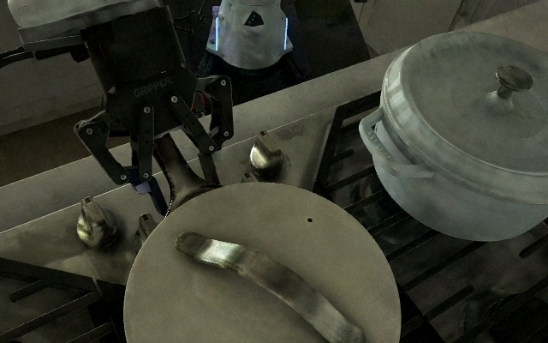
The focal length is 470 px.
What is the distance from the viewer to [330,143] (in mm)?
600

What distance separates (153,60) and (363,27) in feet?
6.617

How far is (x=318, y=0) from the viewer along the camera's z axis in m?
1.239

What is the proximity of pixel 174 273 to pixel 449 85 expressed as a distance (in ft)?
1.164

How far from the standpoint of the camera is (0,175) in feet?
5.538

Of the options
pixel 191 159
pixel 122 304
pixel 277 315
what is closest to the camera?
pixel 277 315

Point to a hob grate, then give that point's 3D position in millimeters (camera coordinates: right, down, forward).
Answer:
[99, 319], at (-171, 145, 459)

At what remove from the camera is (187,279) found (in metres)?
0.345

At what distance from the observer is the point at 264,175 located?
0.602 meters

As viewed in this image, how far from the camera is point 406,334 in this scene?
480 mm

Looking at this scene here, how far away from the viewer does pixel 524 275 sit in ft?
1.899

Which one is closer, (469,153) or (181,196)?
(181,196)

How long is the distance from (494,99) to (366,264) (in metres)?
0.248

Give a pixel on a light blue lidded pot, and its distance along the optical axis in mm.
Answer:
(442, 215), 491 mm

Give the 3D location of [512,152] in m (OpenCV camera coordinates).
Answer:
(0.233, -0.019, 0.457)

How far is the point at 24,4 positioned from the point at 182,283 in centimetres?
21.7

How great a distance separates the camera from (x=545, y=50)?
0.858 m

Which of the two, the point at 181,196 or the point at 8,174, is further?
the point at 8,174

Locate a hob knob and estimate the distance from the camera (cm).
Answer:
(270, 164), 58.6 cm

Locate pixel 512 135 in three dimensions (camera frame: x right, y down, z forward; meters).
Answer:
(0.241, -0.037, 0.472)
